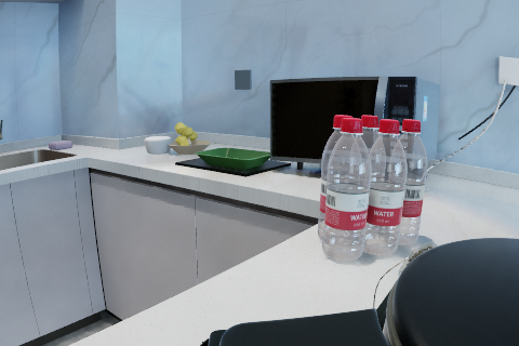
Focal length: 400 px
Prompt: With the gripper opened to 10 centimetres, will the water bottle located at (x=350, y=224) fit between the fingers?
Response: yes

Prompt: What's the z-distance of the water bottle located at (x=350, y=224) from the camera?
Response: about 52.5 centimetres

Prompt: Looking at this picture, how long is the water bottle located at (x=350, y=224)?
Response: about 17.8 centimetres

